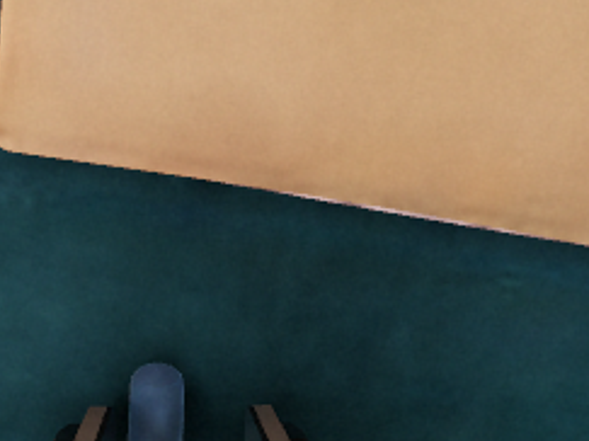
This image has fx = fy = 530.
Estimate depth: pixel column 105, row 420. (Unit: millimetres)
Answer: 126 millimetres
In this picture, how far from the camera is pixel column 442, row 291? (Unit: millimetres)
Answer: 164 millimetres
How far back from the lens is pixel column 345, row 350? (Unit: millimetres)
Answer: 163 millimetres
Of pixel column 461, row 54 and pixel column 498, row 350, is the latter farther from the camera? Yes or no?
Answer: yes
Next, the distance between pixel column 376, row 396 and pixel column 461, row 54. (Unit: millimetres)
Answer: 99 millimetres
For this image, determine the depth of pixel column 376, row 396. (Unit: millimetres)
Answer: 171 millimetres
